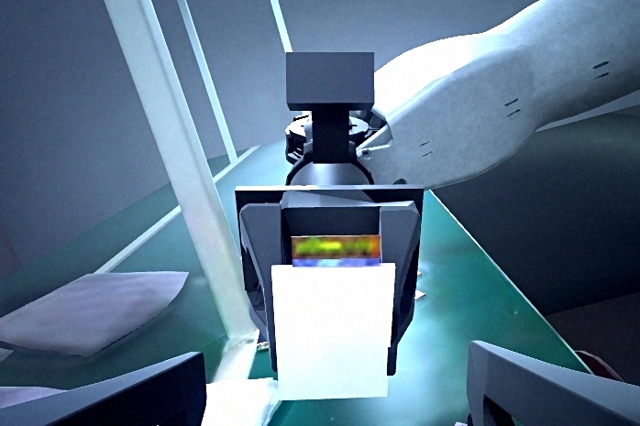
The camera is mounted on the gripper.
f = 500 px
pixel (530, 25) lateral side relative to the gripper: Right
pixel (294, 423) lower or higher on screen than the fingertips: Lower
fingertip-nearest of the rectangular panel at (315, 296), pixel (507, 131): The rectangular panel at (315, 296)
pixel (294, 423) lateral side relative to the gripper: Left
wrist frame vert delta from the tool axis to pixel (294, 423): 23 cm down
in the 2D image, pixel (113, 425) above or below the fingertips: Below
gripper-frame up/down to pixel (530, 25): 11 cm up
